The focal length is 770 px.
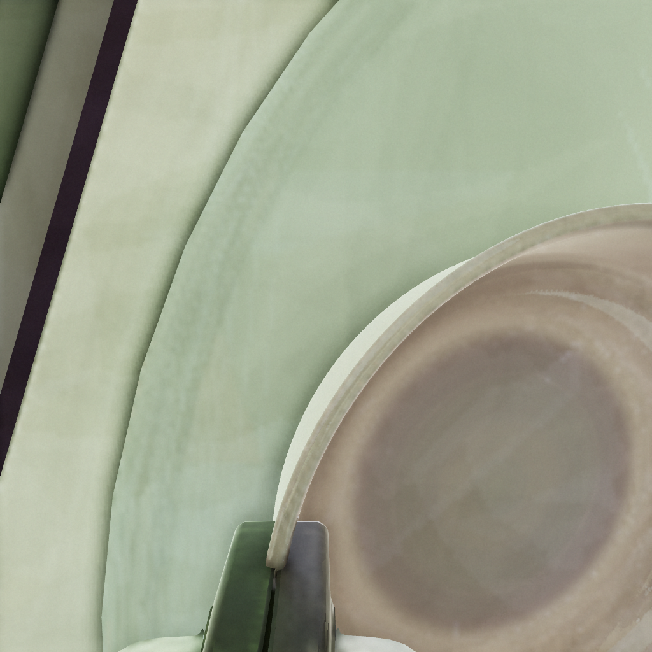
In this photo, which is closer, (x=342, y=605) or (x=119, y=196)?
(x=119, y=196)

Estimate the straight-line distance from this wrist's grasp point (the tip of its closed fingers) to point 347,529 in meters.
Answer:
0.029

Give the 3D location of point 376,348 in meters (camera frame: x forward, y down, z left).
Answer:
(0.101, 0.003, -0.007)

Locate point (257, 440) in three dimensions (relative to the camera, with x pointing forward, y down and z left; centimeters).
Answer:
(14.1, 2.1, 1.3)

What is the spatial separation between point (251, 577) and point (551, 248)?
0.236 ft

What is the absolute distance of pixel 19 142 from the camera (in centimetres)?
15.0

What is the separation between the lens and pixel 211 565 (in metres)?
0.140

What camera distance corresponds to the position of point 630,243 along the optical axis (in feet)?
0.415

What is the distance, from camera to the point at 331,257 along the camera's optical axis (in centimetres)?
14.3

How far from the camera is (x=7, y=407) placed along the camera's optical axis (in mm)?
121

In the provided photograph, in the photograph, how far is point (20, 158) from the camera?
0.482 feet

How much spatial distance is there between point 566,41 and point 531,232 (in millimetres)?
82

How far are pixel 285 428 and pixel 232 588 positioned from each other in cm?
4.8

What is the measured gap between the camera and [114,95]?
122 mm

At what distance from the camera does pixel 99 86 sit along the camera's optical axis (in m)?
0.120

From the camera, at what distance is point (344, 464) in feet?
0.470

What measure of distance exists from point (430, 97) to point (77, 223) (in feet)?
0.234

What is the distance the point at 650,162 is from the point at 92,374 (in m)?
0.142

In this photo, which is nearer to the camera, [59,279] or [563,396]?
[59,279]

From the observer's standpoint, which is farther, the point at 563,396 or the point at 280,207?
the point at 563,396

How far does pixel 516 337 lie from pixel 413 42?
0.195 feet

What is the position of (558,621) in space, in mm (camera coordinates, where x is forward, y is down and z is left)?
(166, 64, -50)

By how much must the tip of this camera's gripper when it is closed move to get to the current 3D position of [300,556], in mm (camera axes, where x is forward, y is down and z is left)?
(-14, -8, -4)

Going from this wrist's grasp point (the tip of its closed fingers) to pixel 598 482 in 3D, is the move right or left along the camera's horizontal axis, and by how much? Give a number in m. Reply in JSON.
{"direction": "right", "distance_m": 0.065}
